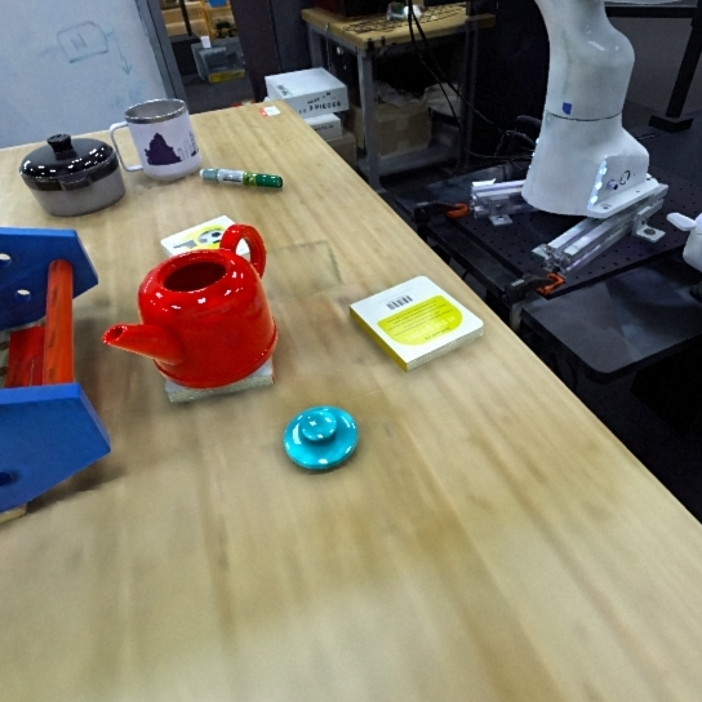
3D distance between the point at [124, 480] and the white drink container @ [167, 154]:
54.5cm
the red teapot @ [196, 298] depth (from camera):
39.5cm
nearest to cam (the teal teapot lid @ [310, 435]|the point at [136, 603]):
The point at [136, 603]
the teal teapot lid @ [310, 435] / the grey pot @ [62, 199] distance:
55.1cm
